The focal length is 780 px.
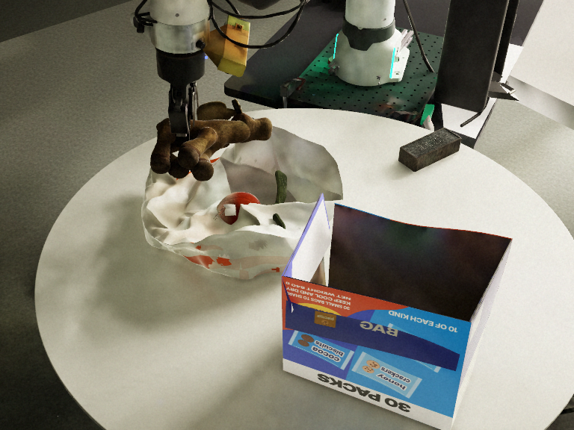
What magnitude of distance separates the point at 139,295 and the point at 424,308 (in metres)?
0.443

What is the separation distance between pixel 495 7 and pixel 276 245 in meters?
0.766

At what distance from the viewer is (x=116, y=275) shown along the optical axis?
4.146ft

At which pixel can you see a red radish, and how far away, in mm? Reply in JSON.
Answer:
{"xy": [229, 203], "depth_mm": 1287}

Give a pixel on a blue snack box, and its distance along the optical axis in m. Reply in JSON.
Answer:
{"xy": [411, 313], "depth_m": 0.915}

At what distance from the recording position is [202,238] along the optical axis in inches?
48.29

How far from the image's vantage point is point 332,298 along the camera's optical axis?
0.950 m

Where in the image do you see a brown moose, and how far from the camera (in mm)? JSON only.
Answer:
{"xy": [214, 134], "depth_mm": 1264}

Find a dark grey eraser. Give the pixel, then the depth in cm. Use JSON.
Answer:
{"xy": [423, 146], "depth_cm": 151.3}

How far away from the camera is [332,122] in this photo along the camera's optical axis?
1.623m

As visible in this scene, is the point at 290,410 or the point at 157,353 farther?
the point at 157,353

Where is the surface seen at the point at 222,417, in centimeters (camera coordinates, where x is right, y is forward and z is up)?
(-8.8, 106.0, -27.5)

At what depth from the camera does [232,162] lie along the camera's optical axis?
4.624 feet

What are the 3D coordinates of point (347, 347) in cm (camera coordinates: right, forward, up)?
(7.8, 101.3, -17.2)

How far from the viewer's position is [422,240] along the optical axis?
106.3 cm

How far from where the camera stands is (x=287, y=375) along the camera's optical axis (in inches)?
43.99

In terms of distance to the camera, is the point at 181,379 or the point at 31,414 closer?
the point at 181,379

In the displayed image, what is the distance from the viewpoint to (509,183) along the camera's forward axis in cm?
148.1

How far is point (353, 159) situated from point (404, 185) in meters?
0.120

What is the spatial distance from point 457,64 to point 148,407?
41.44 inches

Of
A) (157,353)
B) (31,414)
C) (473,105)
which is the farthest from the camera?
(31,414)
